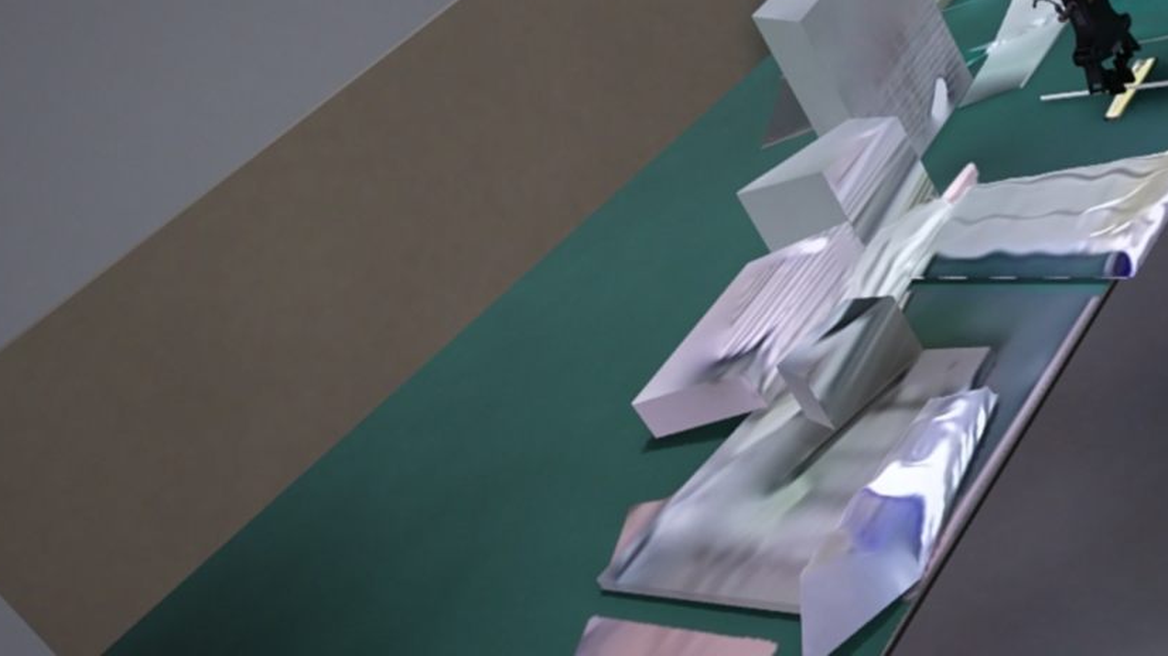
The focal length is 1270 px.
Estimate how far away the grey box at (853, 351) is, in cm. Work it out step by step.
Real size ≈ 13.6 cm
Edge pixels: (798, 402), (900, 309)
Size in pixels = √((900 - 798)² + (402 - 309)²) = 138 px
Depth = focal length · real size / size in pixels = 1270 · 13.6 / 138 = 125.2 cm
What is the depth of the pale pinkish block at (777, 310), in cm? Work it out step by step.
Real size ≈ 31.6 cm
Edge pixels: (676, 432), (849, 224)
Size in pixels = √((849 - 676)² + (432 - 224)²) = 271 px
Depth = focal length · real size / size in pixels = 1270 · 31.6 / 271 = 148.1 cm
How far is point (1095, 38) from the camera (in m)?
1.435
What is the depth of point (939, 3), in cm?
203.3
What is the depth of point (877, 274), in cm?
141.4
